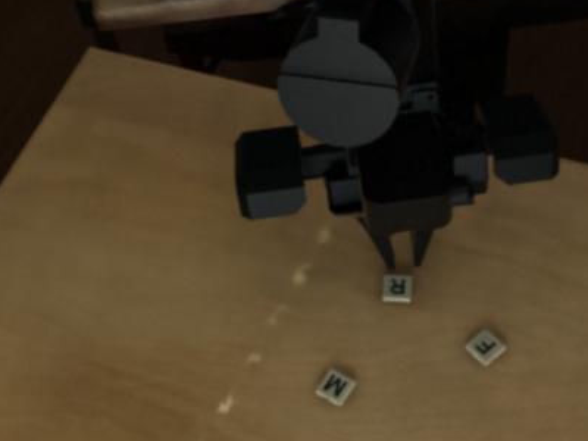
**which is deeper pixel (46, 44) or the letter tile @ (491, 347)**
Pixel (46, 44) is the more distant one.

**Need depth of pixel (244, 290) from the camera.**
I'd estimate 0.676m.

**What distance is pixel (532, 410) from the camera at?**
0.605m.

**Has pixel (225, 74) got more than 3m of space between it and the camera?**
no

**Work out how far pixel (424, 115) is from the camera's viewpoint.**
0.548m, roughly.

